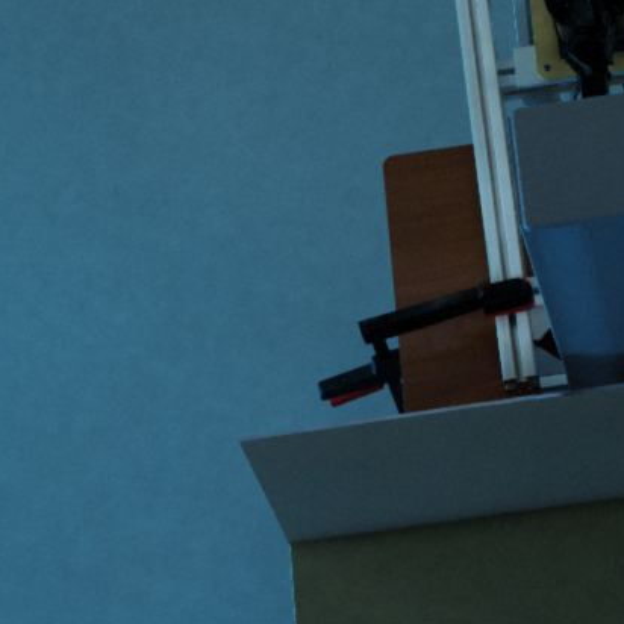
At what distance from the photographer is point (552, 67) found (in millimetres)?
4412

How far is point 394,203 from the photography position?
4.433 meters

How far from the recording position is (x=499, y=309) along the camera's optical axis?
14.108 feet

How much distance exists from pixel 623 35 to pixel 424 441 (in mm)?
503

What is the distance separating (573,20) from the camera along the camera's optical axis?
13.749 feet

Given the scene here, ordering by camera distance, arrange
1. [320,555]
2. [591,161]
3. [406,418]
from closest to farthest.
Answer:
[591,161] → [406,418] → [320,555]

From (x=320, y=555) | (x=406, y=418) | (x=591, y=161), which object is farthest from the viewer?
(x=320, y=555)

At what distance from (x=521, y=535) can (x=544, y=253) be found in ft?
1.880

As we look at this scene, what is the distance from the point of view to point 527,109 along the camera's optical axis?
3902mm

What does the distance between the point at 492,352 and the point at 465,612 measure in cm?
30.4

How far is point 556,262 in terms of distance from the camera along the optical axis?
3.932 m

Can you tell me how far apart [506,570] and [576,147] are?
688mm

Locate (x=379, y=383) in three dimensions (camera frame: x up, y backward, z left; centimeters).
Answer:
(-8.4, -441.2, -7.9)

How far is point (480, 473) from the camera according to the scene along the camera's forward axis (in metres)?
4.294

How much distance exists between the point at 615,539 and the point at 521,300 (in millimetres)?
306

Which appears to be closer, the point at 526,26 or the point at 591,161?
the point at 591,161

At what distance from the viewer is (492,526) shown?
173.27 inches

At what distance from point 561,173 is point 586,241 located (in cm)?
7.7

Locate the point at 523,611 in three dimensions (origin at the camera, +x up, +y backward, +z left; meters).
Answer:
(-0.344, -4.350, -0.243)

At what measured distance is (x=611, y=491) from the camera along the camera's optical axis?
14.338ft

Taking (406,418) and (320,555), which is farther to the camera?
(320,555)

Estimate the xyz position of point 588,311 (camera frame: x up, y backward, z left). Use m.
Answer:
(0.001, -4.027, -0.295)
